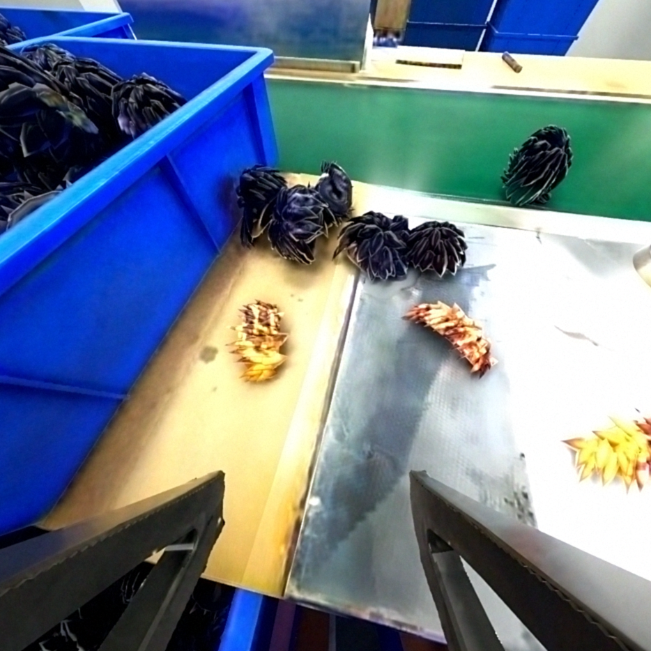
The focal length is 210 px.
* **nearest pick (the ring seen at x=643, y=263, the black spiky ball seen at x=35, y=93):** the black spiky ball
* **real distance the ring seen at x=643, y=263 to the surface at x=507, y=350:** 18.0cm
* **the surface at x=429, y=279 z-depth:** 18.6cm
